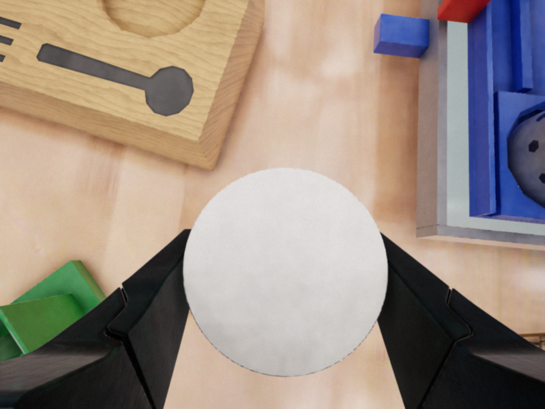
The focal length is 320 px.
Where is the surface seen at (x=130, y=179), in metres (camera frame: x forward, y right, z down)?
(0.236, -0.103, -0.018)

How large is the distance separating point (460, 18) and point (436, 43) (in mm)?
18

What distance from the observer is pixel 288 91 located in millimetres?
254

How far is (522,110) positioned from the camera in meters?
0.184

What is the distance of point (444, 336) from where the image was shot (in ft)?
0.230

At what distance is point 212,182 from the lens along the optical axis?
0.783 ft

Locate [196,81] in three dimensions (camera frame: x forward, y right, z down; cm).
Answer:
(18.2, -4.3, -6.9)

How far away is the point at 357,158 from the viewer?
9.74 inches

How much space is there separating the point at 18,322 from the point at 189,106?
13.5 cm

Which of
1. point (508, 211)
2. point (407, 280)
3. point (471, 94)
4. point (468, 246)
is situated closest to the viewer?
point (407, 280)

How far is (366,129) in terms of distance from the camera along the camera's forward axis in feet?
0.826

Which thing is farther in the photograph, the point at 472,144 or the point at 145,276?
the point at 472,144

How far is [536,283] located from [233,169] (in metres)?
0.238

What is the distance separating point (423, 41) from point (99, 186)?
0.248 metres

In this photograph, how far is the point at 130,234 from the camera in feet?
0.752

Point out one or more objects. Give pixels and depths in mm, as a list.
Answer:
- container (278, 293): 90 mm

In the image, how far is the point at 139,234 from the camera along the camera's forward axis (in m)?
0.230

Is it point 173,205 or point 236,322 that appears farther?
point 173,205
